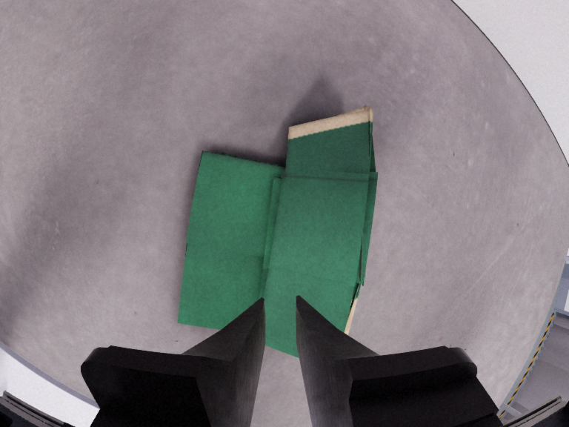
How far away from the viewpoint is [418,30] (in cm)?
31.0

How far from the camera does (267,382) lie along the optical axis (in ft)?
0.95

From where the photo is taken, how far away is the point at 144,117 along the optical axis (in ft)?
0.78

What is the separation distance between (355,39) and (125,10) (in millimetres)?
269

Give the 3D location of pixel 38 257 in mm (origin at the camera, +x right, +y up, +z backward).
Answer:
(-260, -47, -217)

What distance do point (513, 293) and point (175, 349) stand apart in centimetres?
57.5

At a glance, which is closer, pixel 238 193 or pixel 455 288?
pixel 238 193

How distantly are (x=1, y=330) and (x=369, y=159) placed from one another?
0.46m

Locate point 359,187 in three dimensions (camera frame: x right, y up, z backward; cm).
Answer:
(6.0, 2.1, -21.8)

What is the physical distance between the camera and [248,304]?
0.26 m

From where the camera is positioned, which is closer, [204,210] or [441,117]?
[204,210]

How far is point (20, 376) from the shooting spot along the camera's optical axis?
20.0cm

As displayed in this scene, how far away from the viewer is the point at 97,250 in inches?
9.26

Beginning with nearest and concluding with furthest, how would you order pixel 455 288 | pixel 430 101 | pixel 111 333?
pixel 111 333
pixel 430 101
pixel 455 288

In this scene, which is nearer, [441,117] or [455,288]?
[441,117]

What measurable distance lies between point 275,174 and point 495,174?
14.33 inches

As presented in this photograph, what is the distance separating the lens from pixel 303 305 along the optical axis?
0.11 metres

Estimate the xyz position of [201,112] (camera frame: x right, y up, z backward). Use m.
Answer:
(-0.080, 0.098, -0.253)

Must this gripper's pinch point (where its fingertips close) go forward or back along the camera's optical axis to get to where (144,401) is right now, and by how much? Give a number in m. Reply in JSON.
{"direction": "back", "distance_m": 0.078}

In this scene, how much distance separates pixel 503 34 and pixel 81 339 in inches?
30.30

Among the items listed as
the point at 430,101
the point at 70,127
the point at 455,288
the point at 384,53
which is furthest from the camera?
the point at 455,288

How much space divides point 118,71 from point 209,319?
26.5cm

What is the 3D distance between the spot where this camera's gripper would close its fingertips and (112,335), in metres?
0.23

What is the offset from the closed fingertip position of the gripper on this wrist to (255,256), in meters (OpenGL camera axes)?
(-0.025, 0.003, -0.135)

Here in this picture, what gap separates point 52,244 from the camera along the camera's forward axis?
221 millimetres

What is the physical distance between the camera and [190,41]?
24.3 centimetres

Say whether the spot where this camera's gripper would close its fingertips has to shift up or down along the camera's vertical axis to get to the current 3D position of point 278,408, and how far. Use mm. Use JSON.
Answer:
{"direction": "down", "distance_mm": 201}
